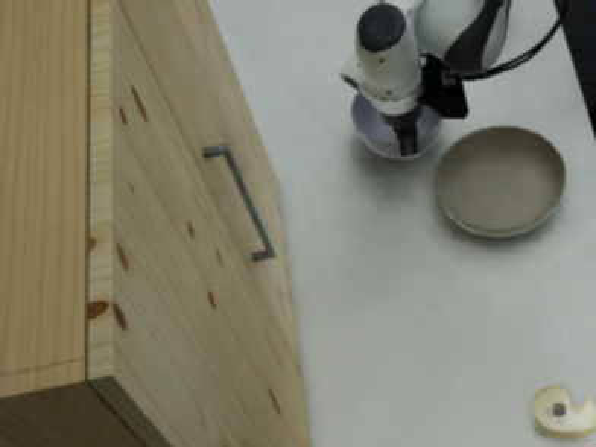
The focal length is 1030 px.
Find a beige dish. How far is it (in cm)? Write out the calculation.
Location: (516, 168)
Endpoints: (434, 181), (565, 181)
Apparent size = 565 - 434 = 131 px
Physical size: about 21.7 cm
Distance from the camera = focal length * physical size / apparent size = 1030 * 21.7 / 131 = 170.6 cm
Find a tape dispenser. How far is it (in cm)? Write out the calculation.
Location: (563, 427)
Endpoints: (565, 389), (565, 439)
Apparent size = 439 - 389 = 50 px
Physical size: about 7.5 cm
Distance from the camera = focal length * physical size / apparent size = 1030 * 7.5 / 50 = 154.5 cm
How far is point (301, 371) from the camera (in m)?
1.64
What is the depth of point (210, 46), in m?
1.41
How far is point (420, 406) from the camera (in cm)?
157.4
